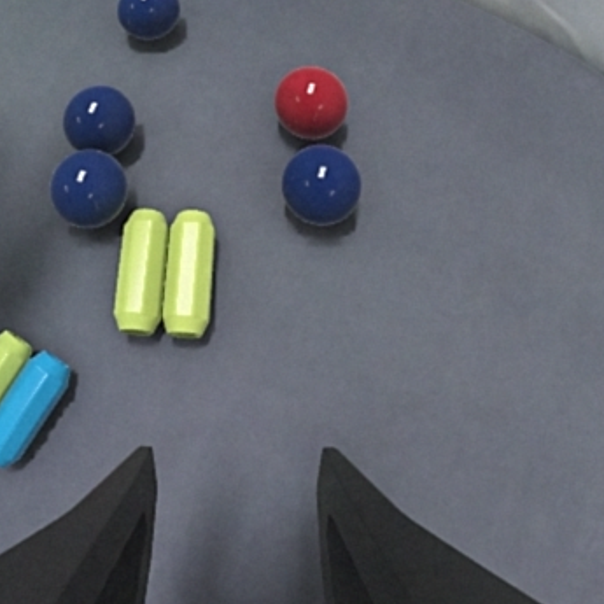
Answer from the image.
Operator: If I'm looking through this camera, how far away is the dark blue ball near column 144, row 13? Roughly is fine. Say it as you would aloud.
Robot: twenty-one centimetres
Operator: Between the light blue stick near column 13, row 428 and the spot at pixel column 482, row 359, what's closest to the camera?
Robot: the light blue stick near column 13, row 428
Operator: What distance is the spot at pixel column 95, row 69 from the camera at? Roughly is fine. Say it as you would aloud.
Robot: twenty-three centimetres
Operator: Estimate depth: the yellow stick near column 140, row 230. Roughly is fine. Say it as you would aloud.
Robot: nineteen centimetres
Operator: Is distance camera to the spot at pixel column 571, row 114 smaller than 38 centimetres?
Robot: yes
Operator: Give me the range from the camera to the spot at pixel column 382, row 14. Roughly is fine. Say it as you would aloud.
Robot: twenty-six centimetres
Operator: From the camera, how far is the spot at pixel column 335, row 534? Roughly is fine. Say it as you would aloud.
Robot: nine centimetres
